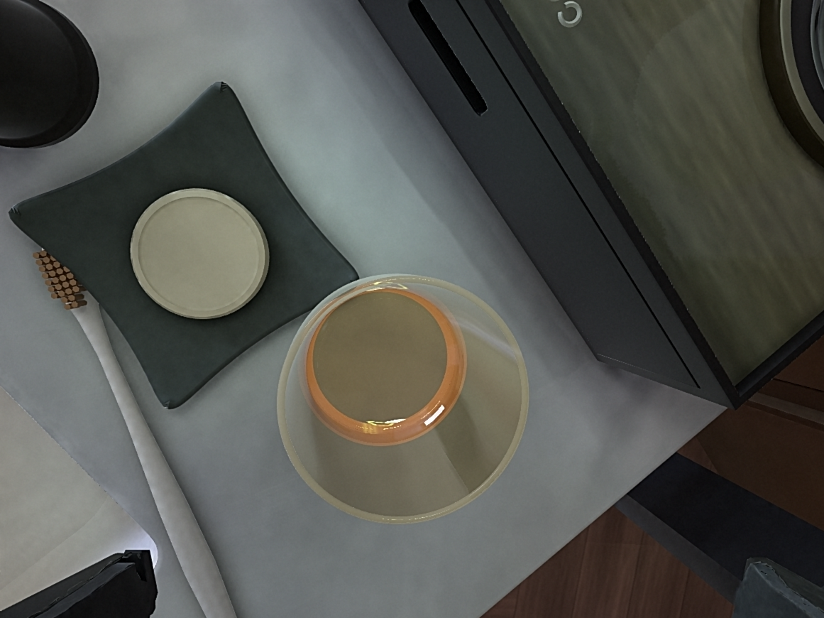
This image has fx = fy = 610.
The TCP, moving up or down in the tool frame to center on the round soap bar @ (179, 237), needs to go 20 mm up.
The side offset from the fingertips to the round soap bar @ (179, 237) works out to 94 mm to the left.
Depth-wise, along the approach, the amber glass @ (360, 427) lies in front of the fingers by 132 mm.
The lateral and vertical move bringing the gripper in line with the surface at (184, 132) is 93 mm to the left and 53 mm up.
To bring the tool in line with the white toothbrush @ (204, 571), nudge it left.
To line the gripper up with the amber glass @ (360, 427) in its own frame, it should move 36 mm to the left and 54 mm down.
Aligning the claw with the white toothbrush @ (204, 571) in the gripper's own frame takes 98 mm to the left and 107 mm down.
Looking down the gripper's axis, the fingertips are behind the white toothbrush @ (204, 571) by 111 mm.
